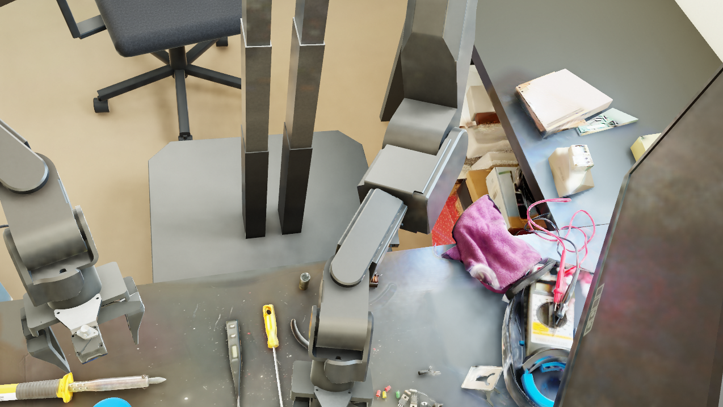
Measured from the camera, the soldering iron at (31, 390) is 2.5 ft away.
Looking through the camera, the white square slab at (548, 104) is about 3.9 ft away.
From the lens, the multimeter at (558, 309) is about 3.0 ft away.
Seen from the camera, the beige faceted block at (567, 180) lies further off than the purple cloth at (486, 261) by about 0.5 ft.
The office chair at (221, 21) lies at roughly 5.5 ft from the camera.
